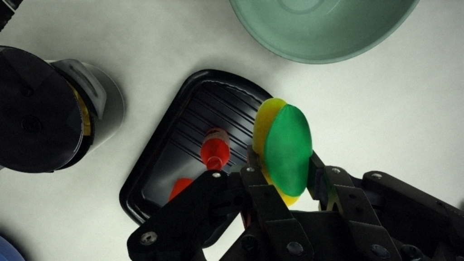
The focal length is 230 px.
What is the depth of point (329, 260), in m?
0.073
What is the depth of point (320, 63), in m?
0.199
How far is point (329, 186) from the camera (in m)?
0.109
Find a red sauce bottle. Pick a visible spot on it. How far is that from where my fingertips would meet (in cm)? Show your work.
Where the fingertips would meet: pixel (278, 155), depth ≈ 17.0 cm
Red sauce bottle: pixel (210, 152), depth ≈ 23.4 cm
Ahead = object depth - fingertip depth = 23.4 - 17.0 = 6.4 cm
Right of the fingertips ≈ -5.7 cm
Down from the fingertips ≈ 0.4 cm
Distance = √(ahead² + right² + down²) = √(6.4² + (-5.7)² + 0.4²) = 8.6 cm
